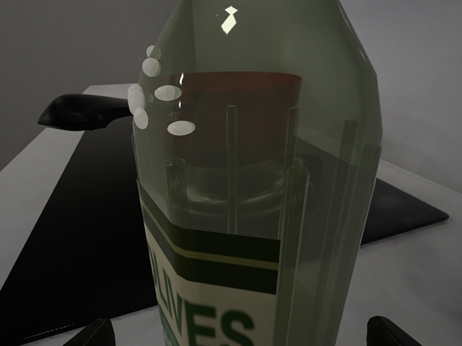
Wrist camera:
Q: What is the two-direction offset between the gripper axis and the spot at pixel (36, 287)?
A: Shift 15.7 centimetres left and 7.8 centimetres down.
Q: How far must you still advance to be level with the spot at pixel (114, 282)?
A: Something like 10.1 centimetres.
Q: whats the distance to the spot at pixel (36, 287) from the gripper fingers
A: Something like 20.0 centimetres.
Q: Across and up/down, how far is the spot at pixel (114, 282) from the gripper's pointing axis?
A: It's 9.7 centimetres left and 7.7 centimetres down in the gripper's frame.
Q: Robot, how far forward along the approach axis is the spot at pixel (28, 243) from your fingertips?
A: The spot at pixel (28, 243) is 14.8 centimetres ahead.
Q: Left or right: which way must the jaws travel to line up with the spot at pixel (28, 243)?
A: I'd say left.
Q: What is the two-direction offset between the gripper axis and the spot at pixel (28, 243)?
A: Aligning the claw with the spot at pixel (28, 243) in gripper coordinates takes 20.1 centimetres left and 7.6 centimetres down.
